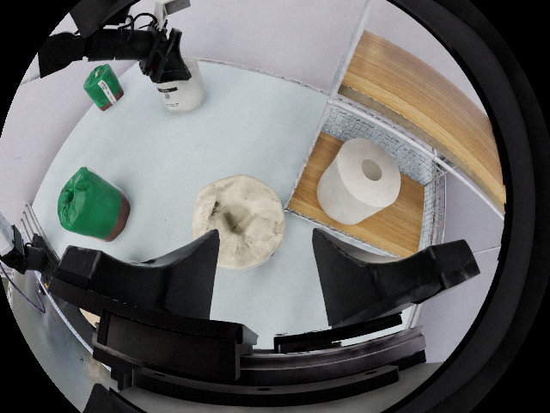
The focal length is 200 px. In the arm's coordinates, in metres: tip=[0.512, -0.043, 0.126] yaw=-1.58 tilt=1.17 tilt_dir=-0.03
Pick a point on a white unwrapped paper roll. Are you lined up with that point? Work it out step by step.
White unwrapped paper roll: at (345, 184)
Going straight down, the gripper lands at: (263, 240)
Offset right in the picture ≈ 0.106 m
Offset up in the picture ≈ 0.069 m
Picture right, in the arm's axes = (cos(yaw), sin(yaw)) = (cos(-1.58), sin(-1.58)) = (-0.009, -1.000)
Picture up, in the arm's axes = (-sin(yaw), cos(yaw)) = (1.000, -0.009)
Move = offset right * picture right + offset up * picture up = 0.106 * (-0.009, -1.000) + 0.069 * (1.000, -0.009) = (0.068, -0.107) m
Target = tip + move = (0.512, -0.043) + (0.068, -0.107) = (0.580, -0.150) m
Distance to move = sqrt(0.068^2 + (-0.107)^2) = 0.127 m
Lined up (within 0.02 m)? 0.127 >= 0.02, so no
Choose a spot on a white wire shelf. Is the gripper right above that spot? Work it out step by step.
White wire shelf: at (352, 39)
Going straight down, the gripper lands at: (263, 240)
Offset right in the picture ≈ 0.043 m
Offset up in the picture ≈ 0.074 m
Picture right, in the arm's axes = (cos(yaw), sin(yaw)) = (cos(-1.58), sin(-1.58)) = (-0.009, -1.000)
Picture up, in the arm's axes = (-sin(yaw), cos(yaw)) = (1.000, -0.009)
Move = offset right * picture right + offset up * picture up = 0.043 * (-0.009, -1.000) + 0.074 * (1.000, -0.009) = (0.074, -0.044) m
Target = tip + move = (0.512, -0.043) + (0.074, -0.044) = (0.586, -0.087) m
Distance to move = sqrt(0.074^2 + (-0.044)^2) = 0.086 m
Lined up (within 0.02 m)? 0.086 >= 0.02, so no
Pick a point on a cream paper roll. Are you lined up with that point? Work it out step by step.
Cream paper roll: at (244, 218)
Going straight down, the gripper lands at: (263, 240)
Offset right in the picture ≈ -0.022 m
Offset up in the picture ≈ 0.030 m
Picture right, in the arm's axes = (cos(yaw), sin(yaw)) = (cos(-1.58), sin(-1.58)) = (-0.009, -1.000)
Picture up, in the arm's axes = (-sin(yaw), cos(yaw)) = (1.000, -0.009)
Move = offset right * picture right + offset up * picture up = -0.022 * (-0.009, -1.000) + 0.030 * (1.000, -0.009) = (0.030, 0.022) m
Target = tip + move = (0.512, -0.043) + (0.030, 0.022) = (0.542, -0.021) m
Distance to move = sqrt(0.030^2 + 0.022^2) = 0.037 m
Lined up (within 0.02 m)? 0.037 >= 0.02, so no
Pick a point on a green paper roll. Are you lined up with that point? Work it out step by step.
Green paper roll: at (95, 218)
Going straight down, the gripper lands at: (263, 240)
Offset right in the picture ≈ -0.281 m
Offset up in the picture ≈ 0.029 m
Picture right, in the arm's axes = (cos(yaw), sin(yaw)) = (cos(-1.58), sin(-1.58)) = (-0.009, -1.000)
Picture up, in the arm's axes = (-sin(yaw), cos(yaw)) = (1.000, -0.009)
Move = offset right * picture right + offset up * picture up = -0.281 * (-0.009, -1.000) + 0.029 * (1.000, -0.009) = (0.032, 0.281) m
Target = tip + move = (0.512, -0.043) + (0.032, 0.281) = (0.544, 0.238) m
Distance to move = sqrt(0.032^2 + 0.281^2) = 0.283 m
Lined up (within 0.02 m)? 0.283 >= 0.02, so no
